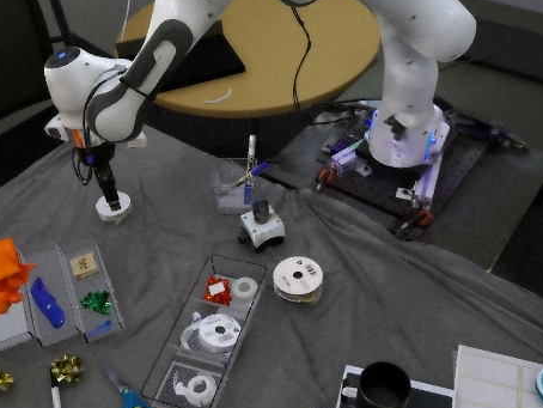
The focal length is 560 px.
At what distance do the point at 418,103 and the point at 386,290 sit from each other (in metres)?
0.401

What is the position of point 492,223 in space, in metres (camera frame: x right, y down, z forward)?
(0.500, 0.045, 1.284)

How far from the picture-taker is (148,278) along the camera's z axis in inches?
47.22

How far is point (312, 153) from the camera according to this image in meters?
1.485

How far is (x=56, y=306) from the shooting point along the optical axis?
108.9 centimetres

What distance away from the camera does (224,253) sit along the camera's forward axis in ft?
4.094

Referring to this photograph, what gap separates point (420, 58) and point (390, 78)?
0.232ft

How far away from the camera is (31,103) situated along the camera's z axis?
2.257 meters

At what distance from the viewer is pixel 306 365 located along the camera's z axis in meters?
1.033

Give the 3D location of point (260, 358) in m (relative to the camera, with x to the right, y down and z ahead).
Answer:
(-0.022, 0.295, 1.053)

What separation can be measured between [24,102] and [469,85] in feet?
5.400

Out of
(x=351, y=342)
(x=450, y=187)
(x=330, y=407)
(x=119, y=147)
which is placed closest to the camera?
(x=330, y=407)

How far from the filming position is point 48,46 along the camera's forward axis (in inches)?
85.92

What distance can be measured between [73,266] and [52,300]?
0.363ft

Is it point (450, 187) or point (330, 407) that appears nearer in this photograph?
point (330, 407)

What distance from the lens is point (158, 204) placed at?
4.494 feet

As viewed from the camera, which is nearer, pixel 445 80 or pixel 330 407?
pixel 330 407
